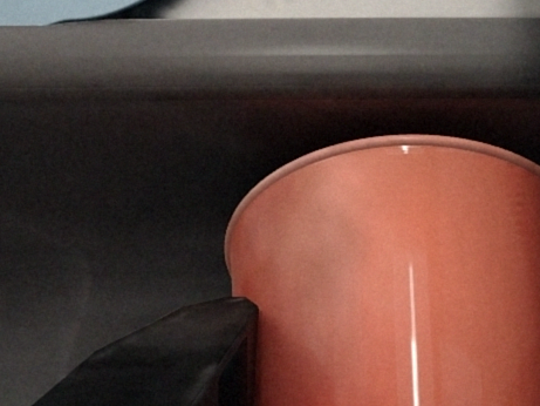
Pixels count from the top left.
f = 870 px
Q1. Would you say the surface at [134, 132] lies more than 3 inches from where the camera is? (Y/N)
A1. Y

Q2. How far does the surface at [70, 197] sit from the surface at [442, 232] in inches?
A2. My estimate is 3 inches.

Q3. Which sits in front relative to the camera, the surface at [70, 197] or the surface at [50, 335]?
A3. The nearer one is the surface at [70, 197].

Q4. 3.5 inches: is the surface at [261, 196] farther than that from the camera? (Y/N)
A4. Y

